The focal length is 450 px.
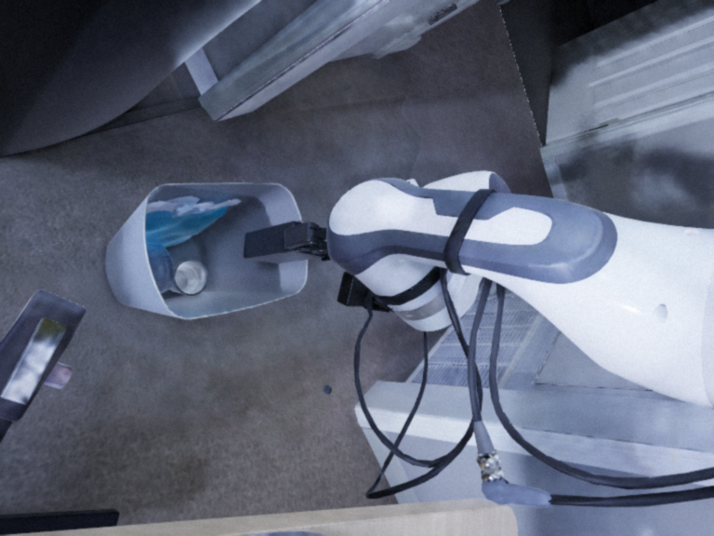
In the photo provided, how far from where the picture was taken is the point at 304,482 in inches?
43.43

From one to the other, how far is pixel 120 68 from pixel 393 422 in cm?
97.1

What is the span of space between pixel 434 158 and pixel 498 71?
86.2 cm

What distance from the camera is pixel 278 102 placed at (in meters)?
1.190

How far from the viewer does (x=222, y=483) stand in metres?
0.954

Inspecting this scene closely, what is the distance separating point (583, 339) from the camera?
0.293m

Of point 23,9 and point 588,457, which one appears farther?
point 588,457

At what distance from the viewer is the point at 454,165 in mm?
1799

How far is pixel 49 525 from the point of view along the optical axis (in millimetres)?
671

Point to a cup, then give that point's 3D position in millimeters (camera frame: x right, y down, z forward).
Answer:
(193, 270), at (-337, 5, 922)

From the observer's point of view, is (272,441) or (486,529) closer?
(486,529)

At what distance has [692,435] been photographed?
74.2cm

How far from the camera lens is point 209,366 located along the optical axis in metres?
0.965

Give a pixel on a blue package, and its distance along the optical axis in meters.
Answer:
(176, 219), 0.781 meters

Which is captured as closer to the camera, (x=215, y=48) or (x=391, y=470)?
(x=215, y=48)

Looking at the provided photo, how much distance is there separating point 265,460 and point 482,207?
91.1 centimetres

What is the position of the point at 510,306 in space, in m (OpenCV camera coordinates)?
(0.540, 0.135, 1.566)

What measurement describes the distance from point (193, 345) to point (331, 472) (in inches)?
20.18

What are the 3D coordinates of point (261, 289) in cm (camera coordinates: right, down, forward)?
(-18.0, 4.1, 84.5)
